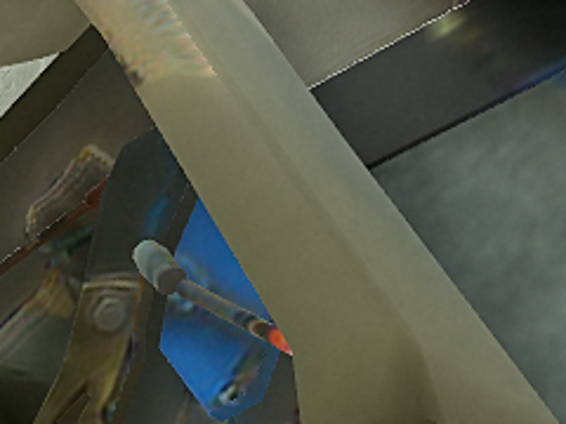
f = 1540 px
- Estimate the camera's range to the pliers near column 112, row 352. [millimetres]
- ~472 mm
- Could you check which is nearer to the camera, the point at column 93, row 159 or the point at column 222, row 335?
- The point at column 222, row 335
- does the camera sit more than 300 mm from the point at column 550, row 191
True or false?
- True
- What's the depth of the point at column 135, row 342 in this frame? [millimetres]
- ~470 mm
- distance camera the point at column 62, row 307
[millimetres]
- ~514 mm
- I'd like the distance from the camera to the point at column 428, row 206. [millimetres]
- ~453 mm
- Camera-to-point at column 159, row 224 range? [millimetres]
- ~482 mm
